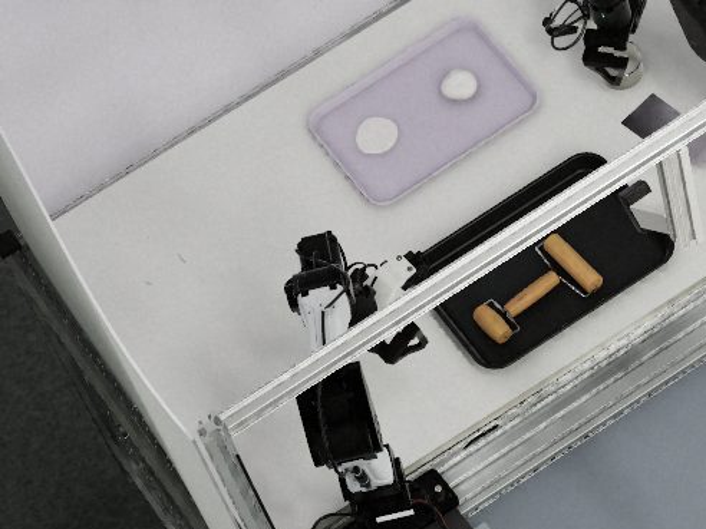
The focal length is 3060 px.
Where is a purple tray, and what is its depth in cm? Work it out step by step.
Position in the image: (421, 136)
Edge pixels: (338, 165), (507, 55)
Size in the image = √((507 − 338)² + (165 − 55)²) = 202 px
Real size ≈ 31.2 cm
Distance = focal length × real size ÷ size in the image = 3060 × 31.2 ÷ 202 = 472.6 cm
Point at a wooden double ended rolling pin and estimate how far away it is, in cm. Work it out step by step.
Position in the image: (558, 253)
Edge pixels: (495, 339), (579, 255)
Size in the image = √((579 − 495)² + (339 − 255)²) = 119 px
Real size ≈ 17.9 cm
Distance = focal length × real size ÷ size in the image = 3060 × 17.9 ÷ 119 = 460.3 cm
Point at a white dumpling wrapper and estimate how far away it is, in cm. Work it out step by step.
Position in the image: (379, 129)
Edge pixels: (355, 136), (397, 136)
Size in the image = 397 − 355 = 42 px
Real size ≈ 6.4 cm
Distance = focal length × real size ÷ size in the image = 3060 × 6.4 ÷ 42 = 466.3 cm
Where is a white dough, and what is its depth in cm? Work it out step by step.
Position in the image: (452, 89)
Edge pixels: (442, 81), (476, 87)
Size in the image = √((476 − 442)² + (87 − 81)²) = 35 px
Real size ≈ 5.3 cm
Distance = focal length × real size ÷ size in the image = 3060 × 5.3 ÷ 35 = 463.4 cm
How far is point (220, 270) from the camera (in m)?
4.582
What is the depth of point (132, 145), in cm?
469.7
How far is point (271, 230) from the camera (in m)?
4.601
